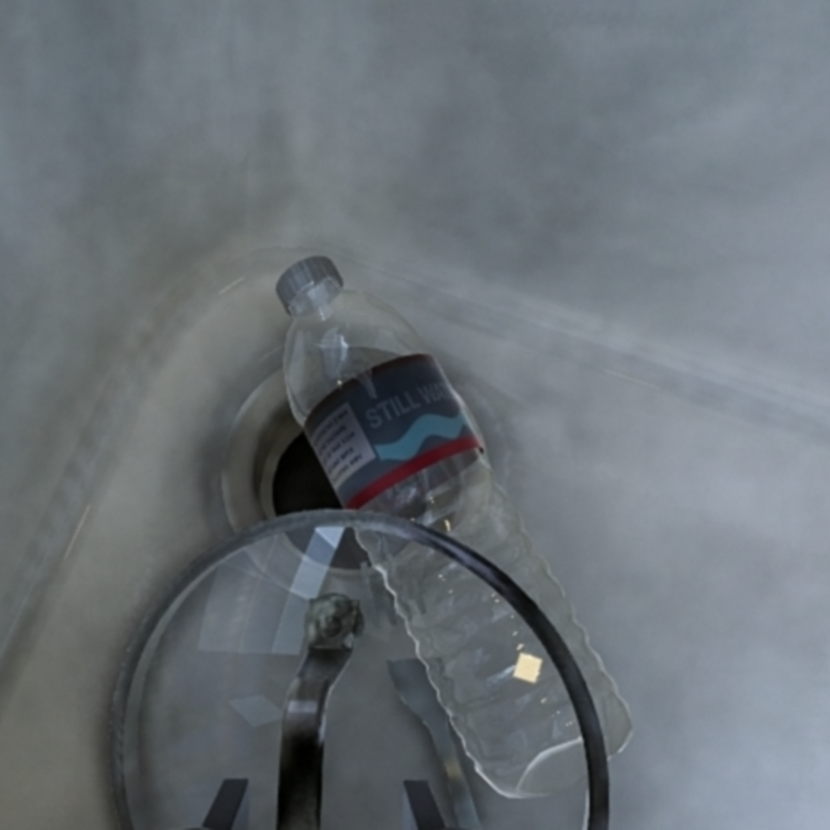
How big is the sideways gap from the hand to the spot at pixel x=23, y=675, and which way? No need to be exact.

12 centimeters to the left

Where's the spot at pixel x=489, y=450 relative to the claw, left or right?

Right

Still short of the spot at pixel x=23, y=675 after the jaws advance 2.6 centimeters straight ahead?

Yes

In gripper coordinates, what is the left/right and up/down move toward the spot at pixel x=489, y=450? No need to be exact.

7 centimeters to the right, then 12 centimeters up

